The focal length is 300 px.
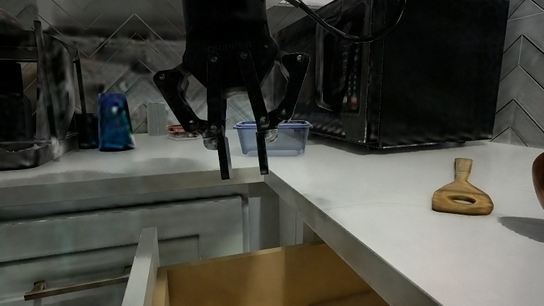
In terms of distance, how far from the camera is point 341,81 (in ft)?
2.170

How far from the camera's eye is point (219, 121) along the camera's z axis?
0.831 ft

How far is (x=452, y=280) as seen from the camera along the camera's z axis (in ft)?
0.661

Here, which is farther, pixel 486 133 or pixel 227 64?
pixel 486 133

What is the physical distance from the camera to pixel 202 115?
1.118m

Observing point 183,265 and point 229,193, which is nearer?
point 183,265

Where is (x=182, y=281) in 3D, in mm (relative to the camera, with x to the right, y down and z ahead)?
(-123, 176, 410)

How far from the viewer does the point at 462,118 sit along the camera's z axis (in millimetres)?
686

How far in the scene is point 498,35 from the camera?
0.681 meters

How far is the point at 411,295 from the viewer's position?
7.92 inches

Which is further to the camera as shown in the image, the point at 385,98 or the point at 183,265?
the point at 385,98

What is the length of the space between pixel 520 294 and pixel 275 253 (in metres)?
0.306

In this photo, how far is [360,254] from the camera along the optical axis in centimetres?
25.9

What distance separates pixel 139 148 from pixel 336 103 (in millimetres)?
493

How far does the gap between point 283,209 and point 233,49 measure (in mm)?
371

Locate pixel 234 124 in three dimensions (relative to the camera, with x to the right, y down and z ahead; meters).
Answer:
(-0.144, -0.111, 1.160)

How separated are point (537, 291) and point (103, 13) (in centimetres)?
118.7
